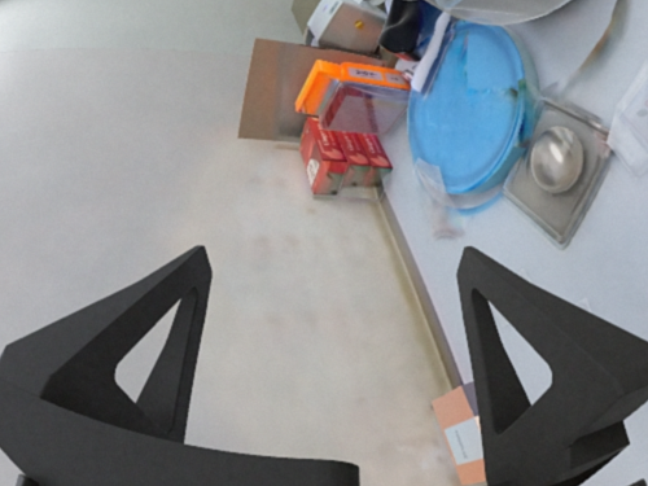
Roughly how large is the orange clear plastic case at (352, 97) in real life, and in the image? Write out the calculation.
Real size ≈ 24.1 cm
Edges: (300, 93), (407, 102)
Size in the image = sqrt((407 - 300)^2 + (102 - 93)^2) = 107 px
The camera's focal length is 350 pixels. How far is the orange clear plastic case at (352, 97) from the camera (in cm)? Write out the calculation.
Distance = focal length * real size / size in the image = 350 * 24.1 / 107 = 78.8 cm
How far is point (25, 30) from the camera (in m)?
1.052
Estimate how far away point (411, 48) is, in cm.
65.7
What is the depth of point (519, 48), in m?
0.438
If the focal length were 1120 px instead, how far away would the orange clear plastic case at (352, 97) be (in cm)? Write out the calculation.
Distance = focal length * real size / size in the image = 1120 * 24.1 / 107 = 252.3 cm
